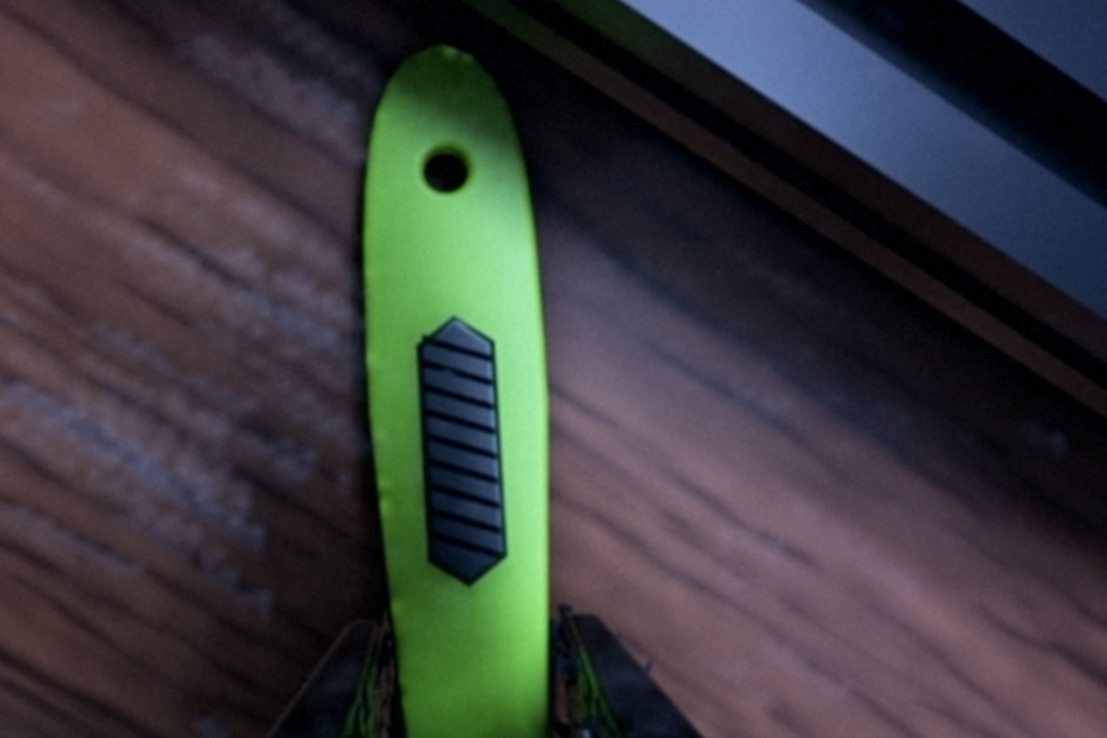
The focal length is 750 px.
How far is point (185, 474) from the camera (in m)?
0.098
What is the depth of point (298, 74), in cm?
9.1
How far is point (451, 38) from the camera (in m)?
0.090
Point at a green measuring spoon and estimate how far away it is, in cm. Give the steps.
Pixel: (428, 301)
Endpoints: (372, 439), (546, 433)
Apparent size = sqrt((546 - 372)**2 + (439 - 433)**2) = 174 px
True size ~ 1.9 cm
Depth = focal length * true size / apparent size = 750 * 1.9 / 174 = 8.2 cm
